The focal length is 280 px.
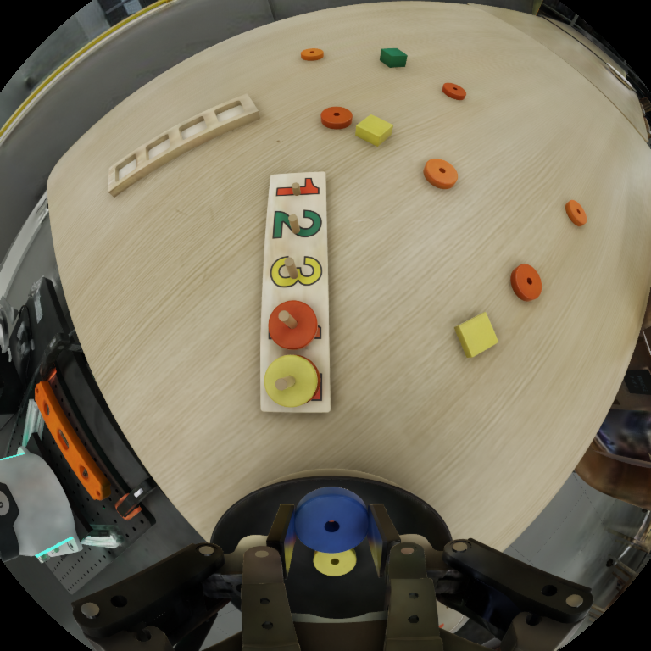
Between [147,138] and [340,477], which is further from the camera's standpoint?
[147,138]

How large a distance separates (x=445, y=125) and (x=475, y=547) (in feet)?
1.311

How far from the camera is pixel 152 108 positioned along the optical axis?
0.289 m

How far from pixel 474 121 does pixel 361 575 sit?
21.34 inches

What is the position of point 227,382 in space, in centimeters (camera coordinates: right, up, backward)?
(-8.2, -4.8, -21.7)

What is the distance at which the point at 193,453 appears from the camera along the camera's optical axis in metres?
0.207

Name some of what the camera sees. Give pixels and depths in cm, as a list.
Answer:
- yellow ring [305,387]: 18.2 cm
- spirit level [43,398]: 23.7 cm
- blue ring [353,509]: 10.9 cm
- red ring [305,325]: 20.0 cm
- wooden tray [177,142]: 24.9 cm

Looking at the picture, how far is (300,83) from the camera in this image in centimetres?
28.0

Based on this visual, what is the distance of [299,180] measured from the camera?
9.20 inches

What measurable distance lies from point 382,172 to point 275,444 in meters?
0.275

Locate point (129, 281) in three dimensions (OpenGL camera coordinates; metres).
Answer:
(-0.205, 0.046, -0.235)

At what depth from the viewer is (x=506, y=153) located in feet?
0.839

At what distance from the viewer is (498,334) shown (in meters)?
0.218

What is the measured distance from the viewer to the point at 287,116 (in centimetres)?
26.6

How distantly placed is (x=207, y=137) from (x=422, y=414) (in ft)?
1.233

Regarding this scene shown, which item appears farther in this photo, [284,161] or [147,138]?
[147,138]

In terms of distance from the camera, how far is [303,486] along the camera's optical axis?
19.5cm

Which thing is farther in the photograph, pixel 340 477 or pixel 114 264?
pixel 114 264
